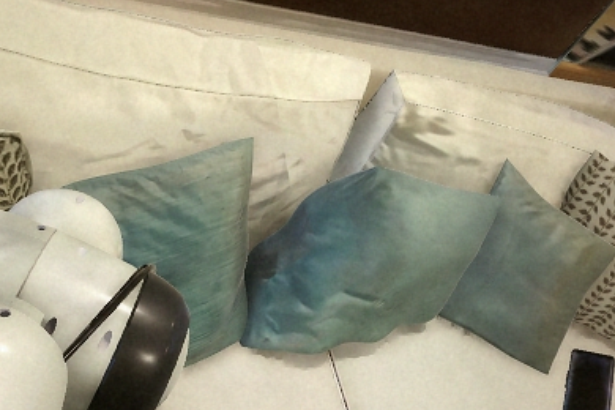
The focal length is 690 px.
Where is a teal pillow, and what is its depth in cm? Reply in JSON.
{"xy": [354, 262], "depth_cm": 124.0}
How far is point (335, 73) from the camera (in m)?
1.299
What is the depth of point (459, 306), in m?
1.501
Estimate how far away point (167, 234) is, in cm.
110.8
